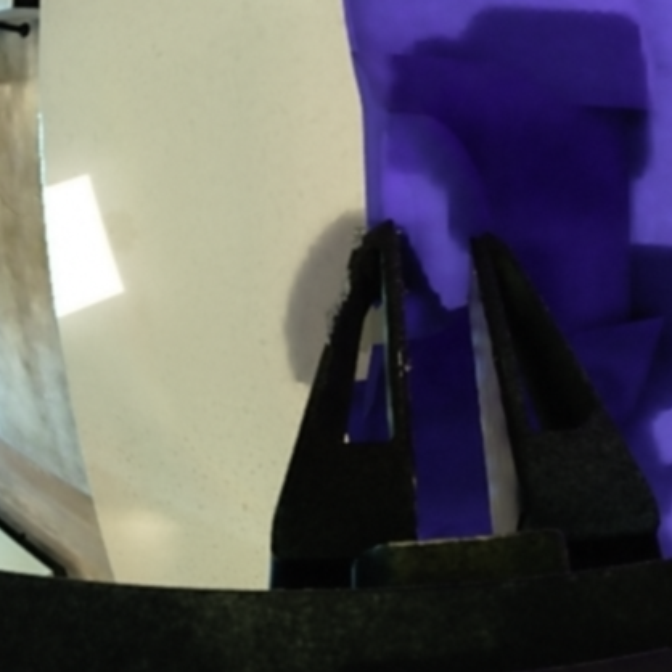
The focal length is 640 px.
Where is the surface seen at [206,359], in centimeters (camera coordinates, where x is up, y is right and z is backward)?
(-1.1, -6.0, -29.0)

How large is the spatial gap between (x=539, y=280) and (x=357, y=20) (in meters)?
0.076

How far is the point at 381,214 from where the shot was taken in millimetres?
120

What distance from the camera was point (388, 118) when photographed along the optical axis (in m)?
0.115

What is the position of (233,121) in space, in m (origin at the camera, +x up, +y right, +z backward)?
(0.084, -0.041, -0.239)

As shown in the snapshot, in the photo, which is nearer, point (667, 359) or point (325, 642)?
point (325, 642)

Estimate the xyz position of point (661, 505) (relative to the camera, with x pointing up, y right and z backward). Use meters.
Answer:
(-0.058, 0.107, -0.187)

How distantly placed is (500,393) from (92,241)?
0.279 metres

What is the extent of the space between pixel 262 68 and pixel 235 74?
1.4 cm

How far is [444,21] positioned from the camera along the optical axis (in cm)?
13.6

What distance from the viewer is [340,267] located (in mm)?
234

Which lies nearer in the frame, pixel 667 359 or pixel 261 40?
pixel 667 359

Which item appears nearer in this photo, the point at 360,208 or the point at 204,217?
the point at 360,208

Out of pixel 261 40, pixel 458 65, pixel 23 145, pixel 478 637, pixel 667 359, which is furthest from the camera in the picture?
pixel 23 145

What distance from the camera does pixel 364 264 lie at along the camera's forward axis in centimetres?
10.8

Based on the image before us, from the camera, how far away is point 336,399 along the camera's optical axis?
0.304 ft

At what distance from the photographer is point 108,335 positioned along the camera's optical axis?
12.87 inches

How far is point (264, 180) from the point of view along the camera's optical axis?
0.787 feet

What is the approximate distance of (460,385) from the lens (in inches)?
5.75

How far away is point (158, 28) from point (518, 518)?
9.95 inches

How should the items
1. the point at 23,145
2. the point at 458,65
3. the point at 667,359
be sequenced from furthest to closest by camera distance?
1. the point at 23,145
2. the point at 667,359
3. the point at 458,65

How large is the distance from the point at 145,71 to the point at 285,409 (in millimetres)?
161

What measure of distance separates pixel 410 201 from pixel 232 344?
178mm
